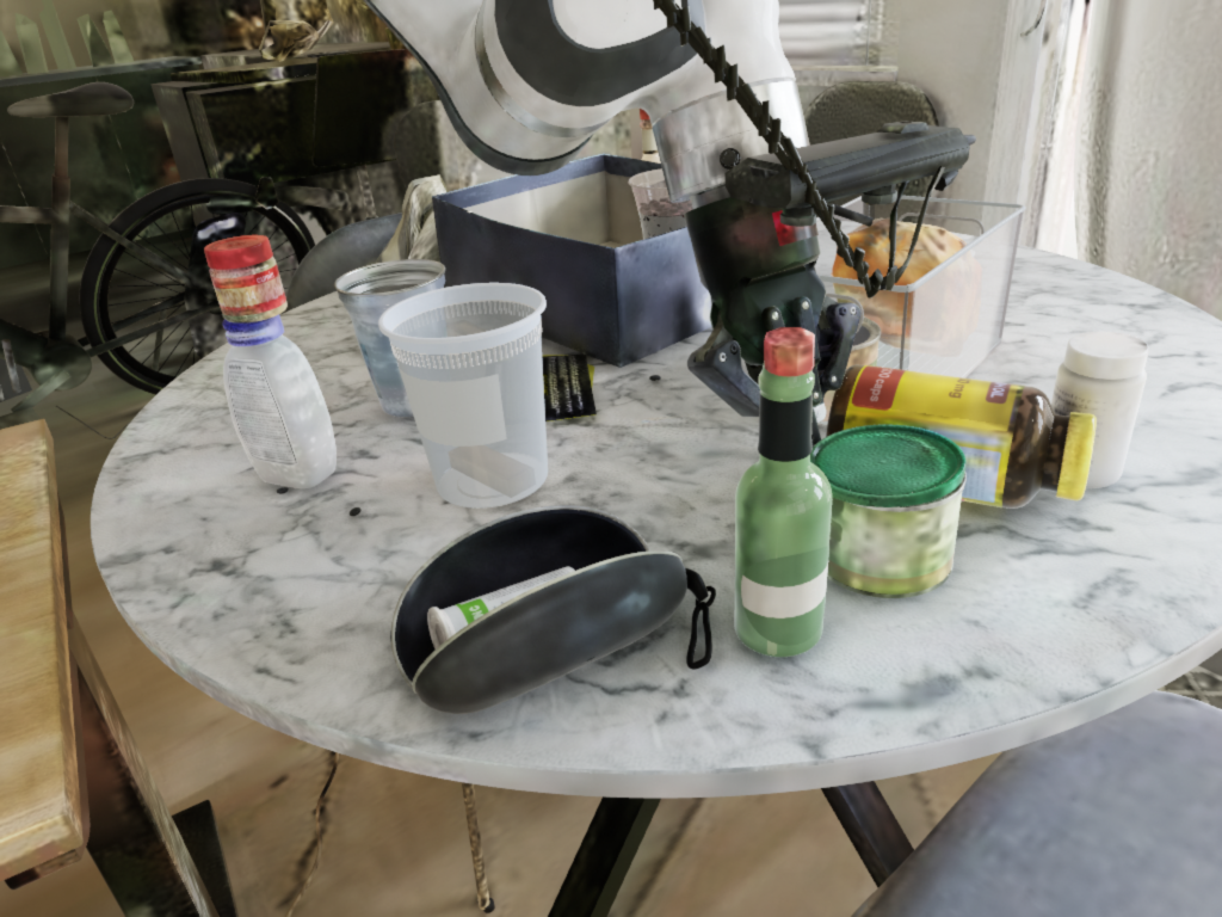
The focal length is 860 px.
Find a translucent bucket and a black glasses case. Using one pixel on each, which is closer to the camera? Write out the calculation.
Translucent bucket: pixel (457, 386), depth ≈ 56.9 cm
Black glasses case: pixel (593, 611), depth ≈ 42.5 cm
Depths: 42.5 < 56.9
Closer: black glasses case
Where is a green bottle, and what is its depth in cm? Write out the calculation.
Position in the image: (782, 480)
Opposite edges: (735, 510), (831, 510)
Apparent size = 831 - 735 = 96 px
Actual size ≈ 4.8 cm
Distance = focal length × actual size / apparent size = 860 × 4.8 / 96 = 43.0 cm
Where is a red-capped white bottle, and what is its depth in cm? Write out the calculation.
Position in the image: (273, 402)
Opposite edges: (256, 345), (304, 488)
Apparent size = √((304 - 256)² + (488 - 345)²) = 151 px
Actual size ≈ 11.6 cm
Distance = focal length × actual size / apparent size = 860 × 11.6 / 151 = 66.1 cm
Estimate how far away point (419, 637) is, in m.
0.48
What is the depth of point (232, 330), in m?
0.61
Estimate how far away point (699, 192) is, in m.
0.51
